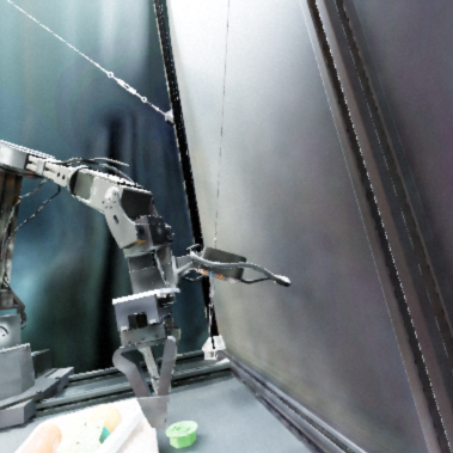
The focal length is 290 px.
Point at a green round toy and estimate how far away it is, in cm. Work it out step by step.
Pixel: (178, 434)
Opposite edges: (169, 437), (195, 431)
Size in pixels = sqrt((195 - 169)^2 + (437 - 431)^2) = 27 px
Physical size ≈ 2.7 cm
Distance from the camera = focal length * physical size / size in pixels = 290 * 2.7 / 27 = 29.0 cm
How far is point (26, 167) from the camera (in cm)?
46.0
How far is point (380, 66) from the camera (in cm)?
16.6
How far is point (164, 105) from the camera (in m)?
0.84
